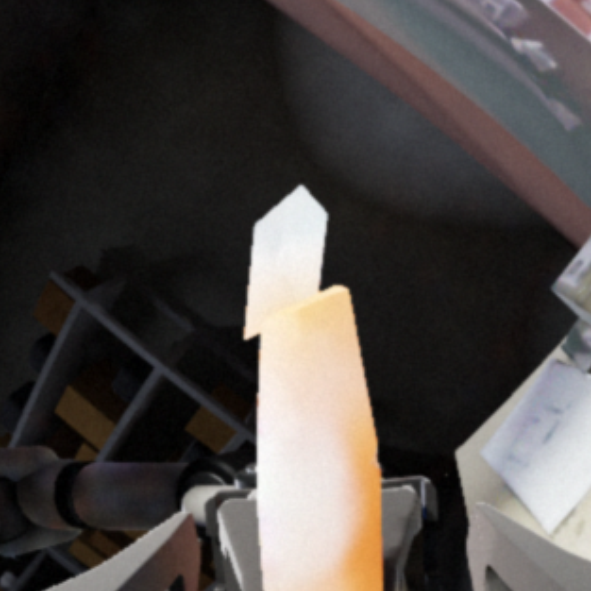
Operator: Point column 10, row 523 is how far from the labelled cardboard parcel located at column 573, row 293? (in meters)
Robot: Around 0.749 m.
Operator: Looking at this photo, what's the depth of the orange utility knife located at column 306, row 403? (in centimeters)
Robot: Around 12.3 cm.
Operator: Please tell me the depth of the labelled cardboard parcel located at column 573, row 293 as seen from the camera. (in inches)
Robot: Around 26.0 in.
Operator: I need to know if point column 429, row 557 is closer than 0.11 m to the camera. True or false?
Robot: False.
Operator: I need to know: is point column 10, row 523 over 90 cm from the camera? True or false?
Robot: False.
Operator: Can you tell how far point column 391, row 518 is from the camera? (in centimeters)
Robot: Around 17.2 cm.
